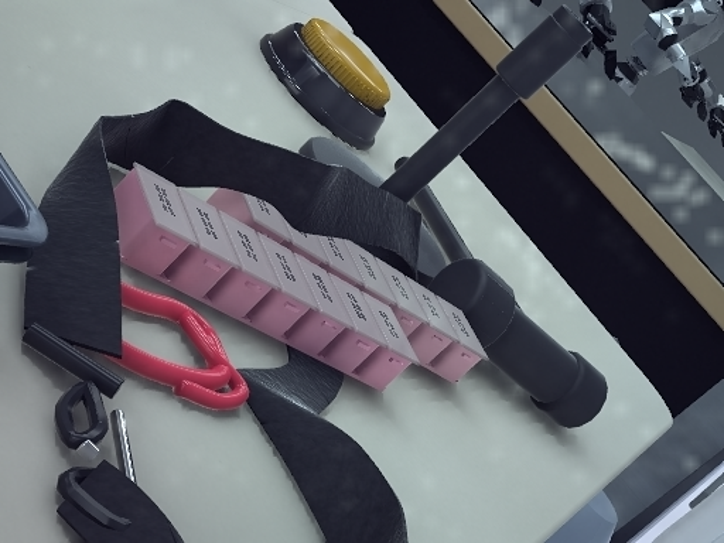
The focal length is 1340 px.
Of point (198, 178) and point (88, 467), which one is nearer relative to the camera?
point (88, 467)

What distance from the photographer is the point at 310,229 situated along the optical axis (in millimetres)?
498

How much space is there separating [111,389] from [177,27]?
0.345m

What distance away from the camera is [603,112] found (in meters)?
1.949

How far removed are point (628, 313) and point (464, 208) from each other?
78.1cm

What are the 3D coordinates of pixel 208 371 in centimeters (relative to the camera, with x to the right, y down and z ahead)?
(-4.5, 2.9, 39.3)

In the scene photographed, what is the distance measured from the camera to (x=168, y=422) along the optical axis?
1.205 feet

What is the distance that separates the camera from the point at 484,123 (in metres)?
0.638

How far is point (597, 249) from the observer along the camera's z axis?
5.240 feet

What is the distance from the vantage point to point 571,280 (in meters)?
1.609

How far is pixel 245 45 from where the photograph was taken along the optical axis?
72.1cm

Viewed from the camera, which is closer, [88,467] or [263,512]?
[88,467]

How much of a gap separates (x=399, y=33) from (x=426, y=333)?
3.878 feet

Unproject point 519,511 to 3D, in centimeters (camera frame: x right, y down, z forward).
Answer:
(6.3, 9.5, 53.1)

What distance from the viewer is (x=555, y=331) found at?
31.52 inches

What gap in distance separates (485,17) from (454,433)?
1165 millimetres

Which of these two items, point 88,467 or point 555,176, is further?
point 555,176
